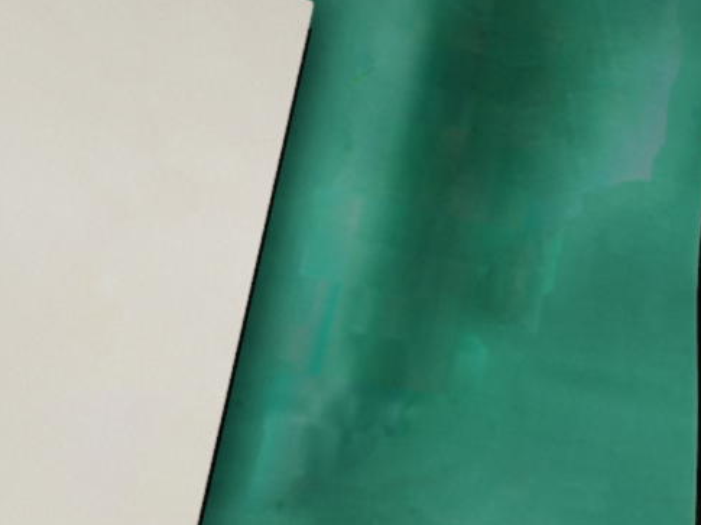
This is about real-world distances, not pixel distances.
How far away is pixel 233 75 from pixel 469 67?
65 millimetres

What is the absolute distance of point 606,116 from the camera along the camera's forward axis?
14.9cm

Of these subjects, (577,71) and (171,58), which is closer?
(171,58)

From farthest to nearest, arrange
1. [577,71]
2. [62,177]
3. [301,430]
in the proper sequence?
[577,71]
[301,430]
[62,177]

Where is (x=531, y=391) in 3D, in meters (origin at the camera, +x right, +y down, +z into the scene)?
(0.044, 0.031, 0.140)

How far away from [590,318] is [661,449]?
0.112ft

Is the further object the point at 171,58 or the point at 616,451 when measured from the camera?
the point at 616,451

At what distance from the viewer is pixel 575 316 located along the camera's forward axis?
0.465 feet

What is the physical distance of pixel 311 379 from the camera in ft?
0.435

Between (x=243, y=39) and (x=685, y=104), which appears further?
(x=685, y=104)

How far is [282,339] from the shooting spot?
0.434 feet

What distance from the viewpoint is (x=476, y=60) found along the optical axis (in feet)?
0.491

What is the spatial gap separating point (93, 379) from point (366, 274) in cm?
6.0

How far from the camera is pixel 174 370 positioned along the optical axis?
4.40 inches

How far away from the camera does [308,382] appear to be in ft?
0.435

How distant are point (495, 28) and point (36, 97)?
112mm

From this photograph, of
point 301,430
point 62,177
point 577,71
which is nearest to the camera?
point 62,177

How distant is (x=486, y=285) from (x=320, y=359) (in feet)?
0.147

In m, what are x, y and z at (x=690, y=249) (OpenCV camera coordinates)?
(0.089, -0.003, 0.145)

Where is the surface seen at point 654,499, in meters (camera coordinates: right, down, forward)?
(0.071, 0.055, 0.136)

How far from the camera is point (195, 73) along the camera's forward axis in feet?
0.386

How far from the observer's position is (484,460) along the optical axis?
0.454 feet

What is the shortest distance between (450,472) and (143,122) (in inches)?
4.01
